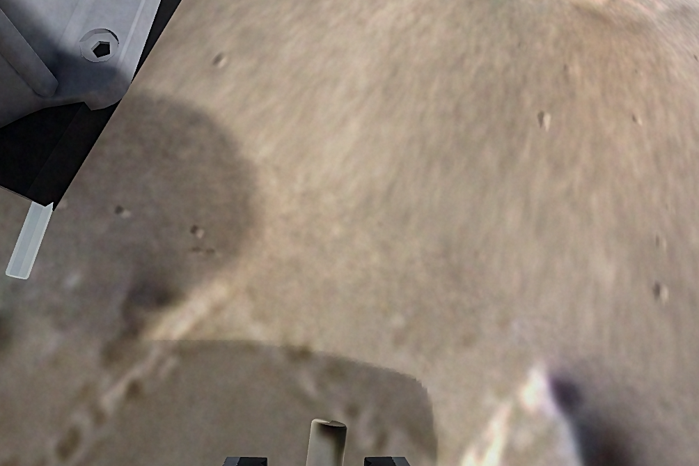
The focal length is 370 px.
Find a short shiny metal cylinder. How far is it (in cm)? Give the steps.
Position in the image: (328, 445)
Edges: (307, 457), (343, 461)
Span in pixels = √((343 - 307)² + (461 - 457)²) = 36 px
Physical span ≈ 1.4 cm
Distance from the camera = focal length · physical span / span in pixels = 370 · 1.4 / 36 = 14.4 cm
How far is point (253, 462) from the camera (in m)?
0.130
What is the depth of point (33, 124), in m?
0.156
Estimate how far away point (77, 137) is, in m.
0.163
